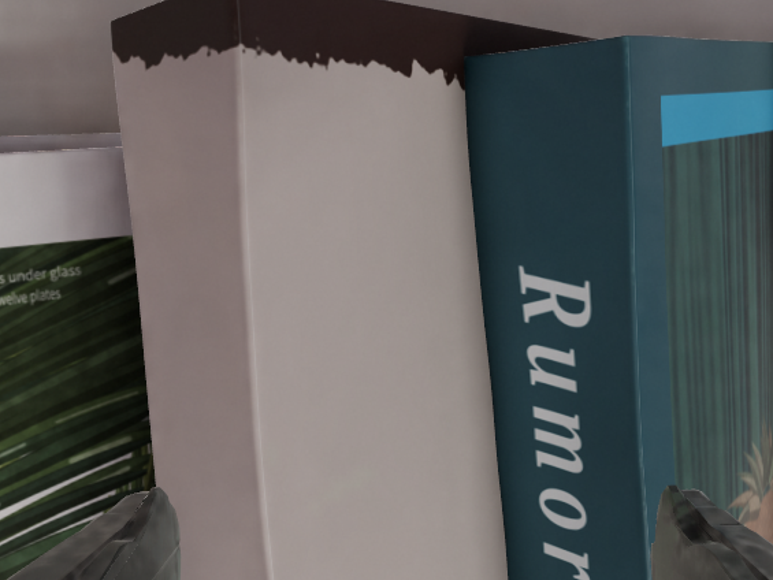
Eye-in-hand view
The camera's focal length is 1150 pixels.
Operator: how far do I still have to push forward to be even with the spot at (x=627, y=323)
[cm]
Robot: Approx. 9.2 centimetres
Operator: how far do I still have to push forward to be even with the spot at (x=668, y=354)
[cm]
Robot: Approx. 9.6 centimetres
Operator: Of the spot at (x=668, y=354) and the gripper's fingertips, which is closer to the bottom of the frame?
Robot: The gripper's fingertips
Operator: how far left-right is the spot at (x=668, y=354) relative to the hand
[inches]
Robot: Right by 2.2 inches
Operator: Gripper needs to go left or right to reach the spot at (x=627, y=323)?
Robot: Right
